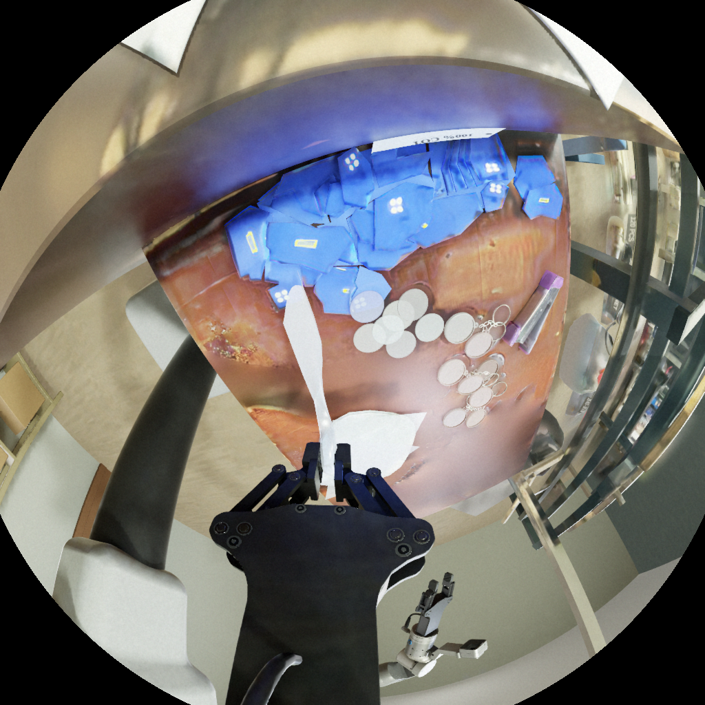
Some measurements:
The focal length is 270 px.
The thin translucent sheet at 308,332 lies at roughly 15.5 centimeters from the camera.
From the lens, the blue fabric tag at 362,226 is about 22.3 centimeters away.
Given the surface at 100,512 and the surface at 396,546, the farther one from the lens is the surface at 100,512.
The surface at 151,434 is at a depth of 35.5 centimeters.
Comparing how far the surface at 368,596 and the surface at 243,535 are from the camera, the nearer is the surface at 368,596.
